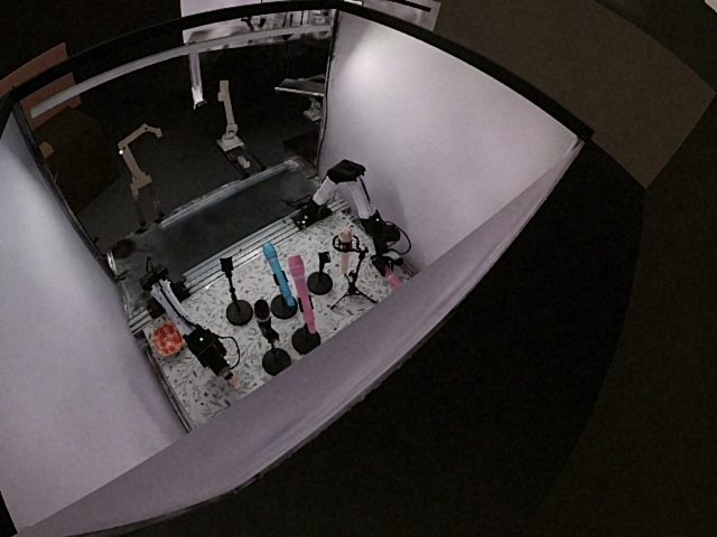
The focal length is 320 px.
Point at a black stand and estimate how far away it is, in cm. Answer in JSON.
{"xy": [242, 309], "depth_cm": 120.1}
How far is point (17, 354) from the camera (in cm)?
27.0
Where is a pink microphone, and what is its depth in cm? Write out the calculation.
Location: (309, 314)
Edge pixels: (294, 255), (310, 333)
Apparent size = √((310 − 294)² + (333 − 255)²) = 80 px
Actual size ≈ 23.4 cm
Depth = focal length × actual size ÷ apparent size = 320 × 23.4 ÷ 80 = 93.6 cm
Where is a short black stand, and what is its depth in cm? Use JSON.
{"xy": [316, 286], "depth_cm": 131.8}
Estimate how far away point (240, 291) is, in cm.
126.5
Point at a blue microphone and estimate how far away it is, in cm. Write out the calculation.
Location: (268, 253)
Edge pixels: (266, 242), (289, 305)
Apparent size = √((289 − 266)² + (305 − 242)²) = 67 px
Actual size ≈ 23.2 cm
Depth = focal length × actual size ÷ apparent size = 320 × 23.2 ÷ 67 = 110.8 cm
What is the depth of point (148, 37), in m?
0.604
